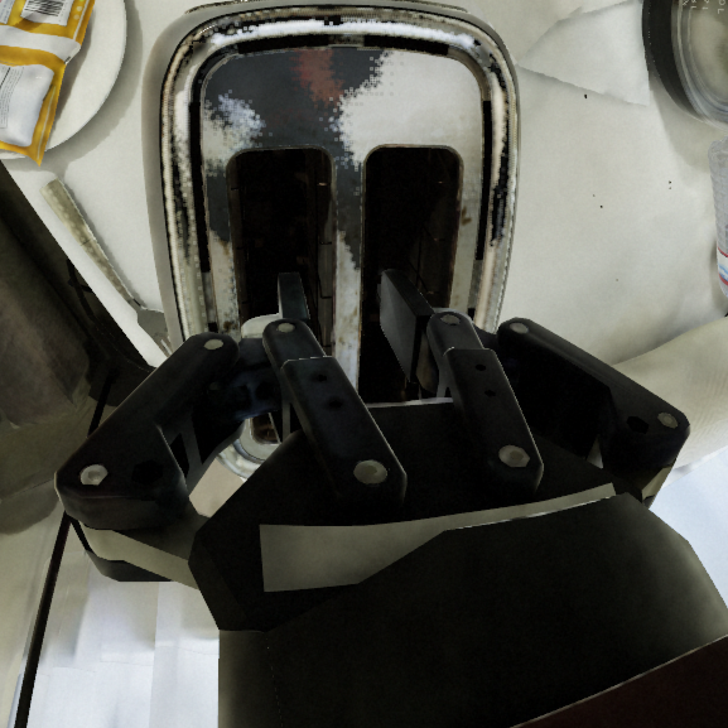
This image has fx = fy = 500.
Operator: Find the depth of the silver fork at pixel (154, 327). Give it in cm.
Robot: 37.9 centimeters
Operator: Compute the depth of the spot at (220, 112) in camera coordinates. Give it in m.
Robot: 0.148 meters
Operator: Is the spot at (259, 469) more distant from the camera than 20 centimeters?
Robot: No
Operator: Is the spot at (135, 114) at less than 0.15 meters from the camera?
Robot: No
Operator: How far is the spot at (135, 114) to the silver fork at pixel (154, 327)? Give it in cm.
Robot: 17.2 centimeters
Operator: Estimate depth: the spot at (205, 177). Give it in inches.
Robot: 6.3 inches
